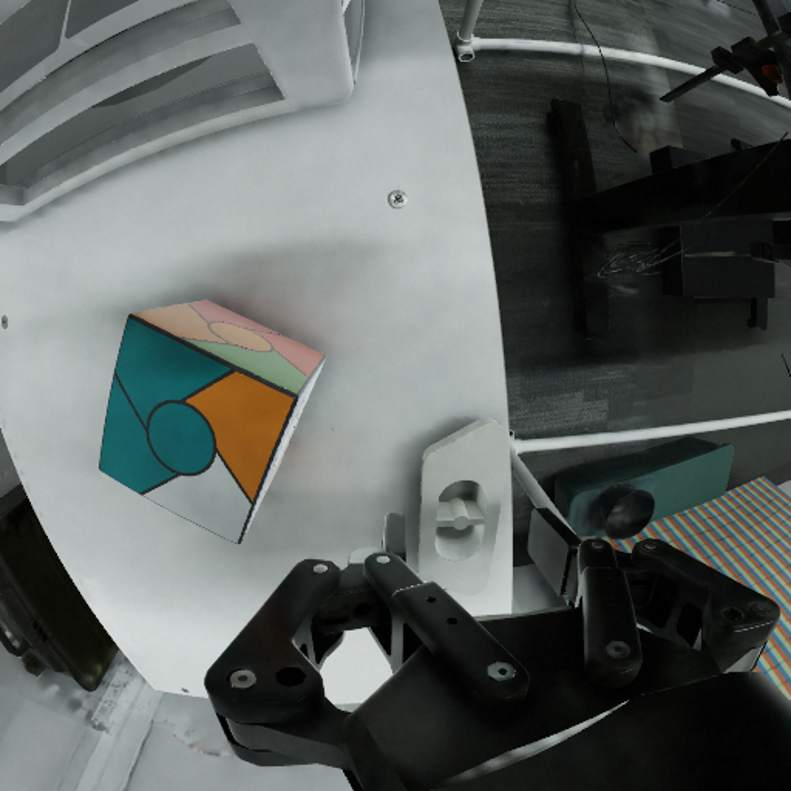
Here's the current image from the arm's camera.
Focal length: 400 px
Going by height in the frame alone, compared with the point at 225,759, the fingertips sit higher.
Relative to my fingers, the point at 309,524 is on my left.
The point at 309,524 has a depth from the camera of 18 cm.
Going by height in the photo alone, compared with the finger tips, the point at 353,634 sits lower.
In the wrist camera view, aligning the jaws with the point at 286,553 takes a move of 9 cm to the left and 3 cm down.
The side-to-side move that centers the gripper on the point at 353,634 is 6 cm to the left.
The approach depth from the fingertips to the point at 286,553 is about 2 cm.
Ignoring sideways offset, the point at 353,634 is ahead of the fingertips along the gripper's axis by 3 cm.
